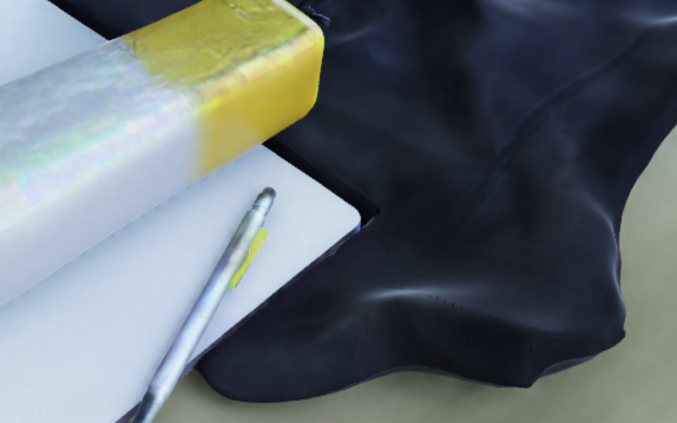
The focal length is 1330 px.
* **the long wrapped package at pixel (8, 219) depth value:** 500 mm.
* **camera depth of the pen at pixel (219, 276):** 544 mm.
* **pixel (536, 362) camera distance:** 483 mm.
* **range to pixel (596, 420):** 534 mm.
